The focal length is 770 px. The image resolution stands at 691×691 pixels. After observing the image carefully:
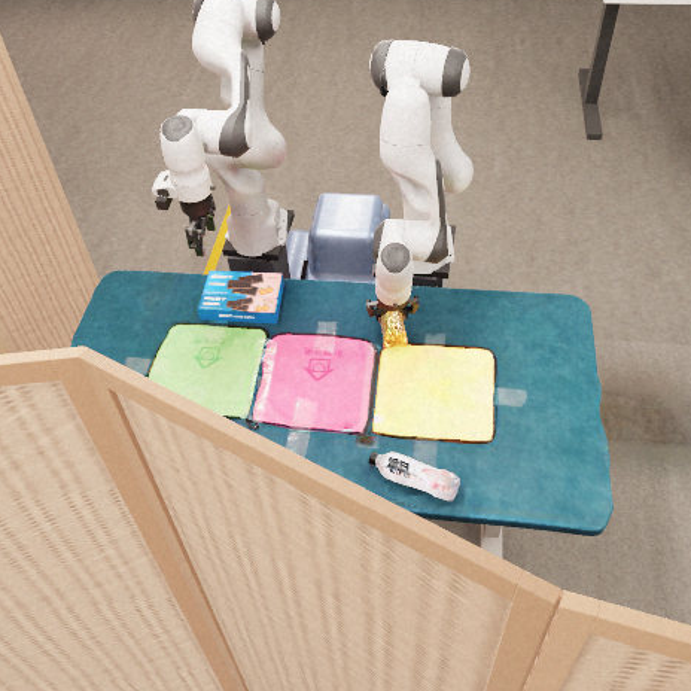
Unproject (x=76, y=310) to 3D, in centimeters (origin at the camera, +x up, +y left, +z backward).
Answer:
(12.8, 97.9, -281.8)

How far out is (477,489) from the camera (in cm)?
176.6

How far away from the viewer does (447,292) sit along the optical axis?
2.165 meters

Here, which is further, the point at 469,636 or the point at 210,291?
the point at 210,291

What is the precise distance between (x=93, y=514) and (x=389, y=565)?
497mm

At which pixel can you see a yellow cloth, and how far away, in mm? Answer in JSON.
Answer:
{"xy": [405, 384], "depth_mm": 1961}

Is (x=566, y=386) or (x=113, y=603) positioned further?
(x=566, y=386)

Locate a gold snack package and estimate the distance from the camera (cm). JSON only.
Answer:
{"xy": [393, 328], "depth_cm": 201.0}

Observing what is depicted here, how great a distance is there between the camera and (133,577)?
123.0 cm

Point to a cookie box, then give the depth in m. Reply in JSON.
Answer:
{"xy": [224, 310], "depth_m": 2.100}

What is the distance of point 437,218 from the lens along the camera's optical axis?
5.853ft

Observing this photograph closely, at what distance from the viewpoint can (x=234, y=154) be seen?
1712mm

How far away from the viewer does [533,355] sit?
2.008 metres

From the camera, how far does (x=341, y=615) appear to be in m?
0.957

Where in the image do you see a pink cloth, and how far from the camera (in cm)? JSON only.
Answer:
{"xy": [307, 390], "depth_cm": 196.2}

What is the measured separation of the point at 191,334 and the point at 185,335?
0.016m

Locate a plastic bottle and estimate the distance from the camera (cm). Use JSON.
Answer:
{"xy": [413, 468], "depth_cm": 173.8}

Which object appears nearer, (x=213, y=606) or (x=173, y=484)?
(x=173, y=484)

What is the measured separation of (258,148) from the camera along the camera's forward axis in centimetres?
200.1

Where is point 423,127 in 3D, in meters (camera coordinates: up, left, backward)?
(0.467, -0.167, -1.651)

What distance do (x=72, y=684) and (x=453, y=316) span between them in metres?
1.258

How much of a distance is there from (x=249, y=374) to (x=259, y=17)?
2.897ft
